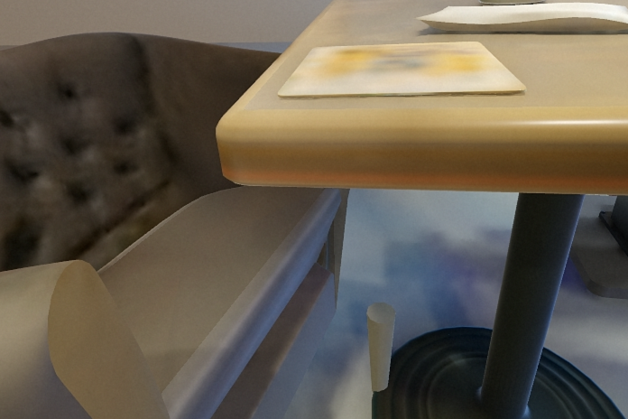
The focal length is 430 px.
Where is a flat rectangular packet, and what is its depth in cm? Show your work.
Pixel: (409, 75)
Edge pixels: (294, 71), (505, 67)
Size in pixels = √((505 − 294)² + (71 − 67)²) = 211 px
Physical size ≈ 10.4 cm
Distance from the camera = focal length × physical size / size in pixels = 430 × 10.4 / 211 = 21.2 cm
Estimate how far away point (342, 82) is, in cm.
20.2
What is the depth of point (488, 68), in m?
0.205
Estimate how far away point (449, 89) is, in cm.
18.1
